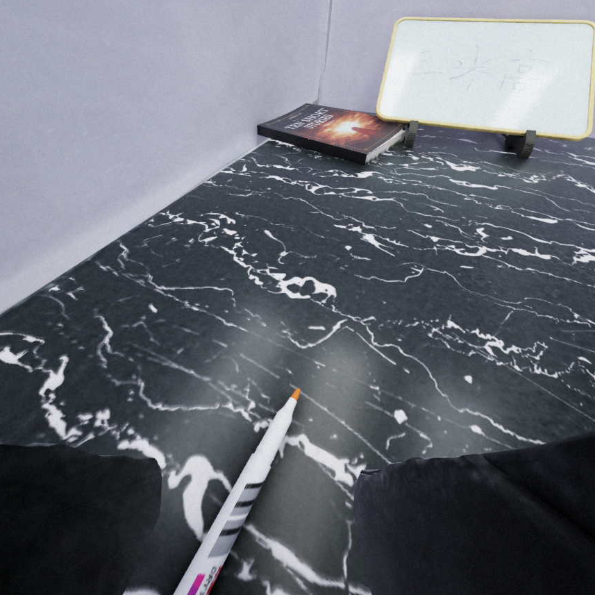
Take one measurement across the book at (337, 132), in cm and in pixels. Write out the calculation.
Real size ≈ 21.0 cm
Opposite edges: (276, 118), (393, 146)
Size in the image = √((393 - 276)² + (146 - 118)²) = 120 px
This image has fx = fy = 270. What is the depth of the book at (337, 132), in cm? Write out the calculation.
Distance from the camera = focal length × real size / size in the image = 270 × 21.0 / 120 = 47.2 cm
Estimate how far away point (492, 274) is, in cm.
21.1
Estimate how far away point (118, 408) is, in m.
0.14
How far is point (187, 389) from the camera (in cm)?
14.4
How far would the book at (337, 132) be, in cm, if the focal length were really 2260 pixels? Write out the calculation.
Distance from the camera = focal length × real size / size in the image = 2260 × 21.0 / 120 = 395.5 cm
